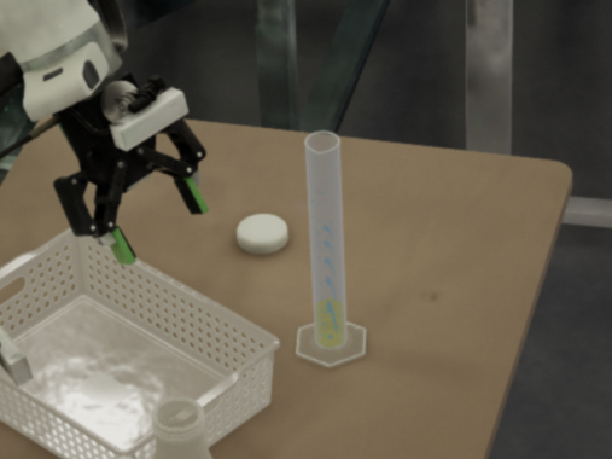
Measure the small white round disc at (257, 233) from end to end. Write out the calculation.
Real span ~ 5.2 cm
Endpoints: (236, 233), (286, 233)
Apparent span = 286 - 236 = 50 px
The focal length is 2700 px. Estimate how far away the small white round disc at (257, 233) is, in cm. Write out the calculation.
Depth = focal length * real span / apparent span = 2700 * 5.2 / 50 = 280.8 cm
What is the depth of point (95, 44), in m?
2.503
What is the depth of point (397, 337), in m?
2.661
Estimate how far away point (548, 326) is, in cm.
409.2
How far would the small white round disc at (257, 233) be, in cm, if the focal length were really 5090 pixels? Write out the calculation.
Depth = focal length * real span / apparent span = 5090 * 5.2 / 50 = 529.4 cm
